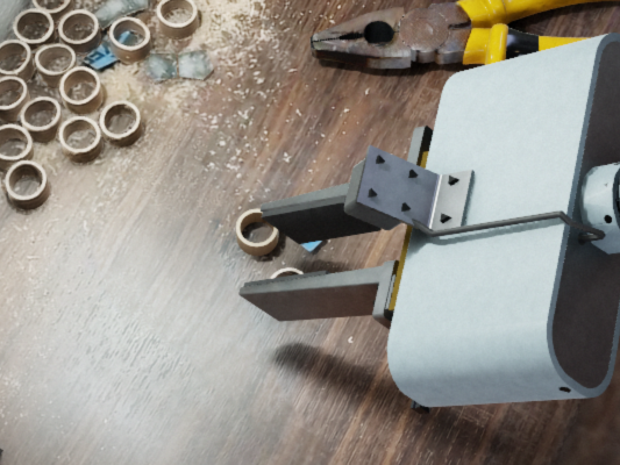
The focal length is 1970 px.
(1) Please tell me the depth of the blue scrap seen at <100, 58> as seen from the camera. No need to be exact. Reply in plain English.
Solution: It's about 100 centimetres away.
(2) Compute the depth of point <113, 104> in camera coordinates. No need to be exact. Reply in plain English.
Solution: Roughly 98 centimetres from the viewpoint.
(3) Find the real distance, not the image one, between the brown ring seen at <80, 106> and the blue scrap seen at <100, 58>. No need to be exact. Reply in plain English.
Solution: Roughly 3 centimetres.
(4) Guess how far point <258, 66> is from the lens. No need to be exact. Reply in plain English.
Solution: The depth is 101 centimetres.
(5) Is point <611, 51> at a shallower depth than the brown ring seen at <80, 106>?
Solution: Yes
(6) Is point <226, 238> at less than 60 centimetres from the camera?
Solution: No
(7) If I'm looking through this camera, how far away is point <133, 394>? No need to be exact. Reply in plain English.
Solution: Point <133, 394> sits about 93 centimetres away.
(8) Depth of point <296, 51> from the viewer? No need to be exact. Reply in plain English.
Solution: It's 101 centimetres away.
